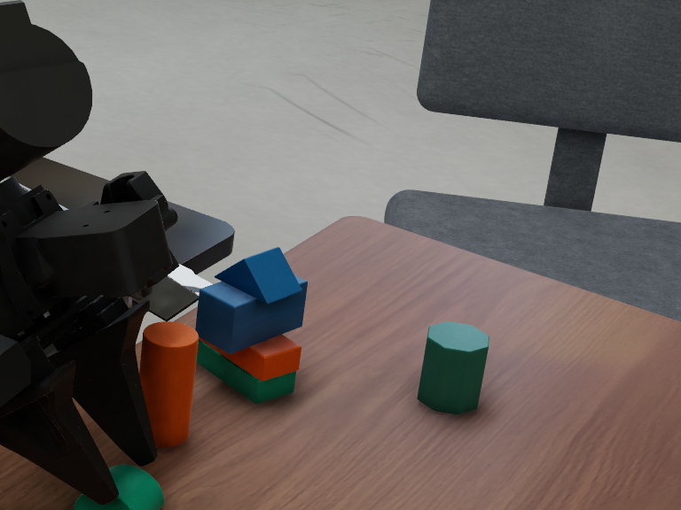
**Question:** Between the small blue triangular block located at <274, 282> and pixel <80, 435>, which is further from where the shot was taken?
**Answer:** The small blue triangular block located at <274, 282>.

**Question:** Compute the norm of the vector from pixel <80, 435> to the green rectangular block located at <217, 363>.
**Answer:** 0.183 m.

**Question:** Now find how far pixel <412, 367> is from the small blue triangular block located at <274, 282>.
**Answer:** 0.122 m.

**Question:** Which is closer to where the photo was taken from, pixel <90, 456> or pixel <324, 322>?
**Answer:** Pixel <90, 456>.

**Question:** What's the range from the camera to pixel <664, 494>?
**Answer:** 0.917 m.

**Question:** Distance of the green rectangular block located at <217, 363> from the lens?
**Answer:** 0.968 m.

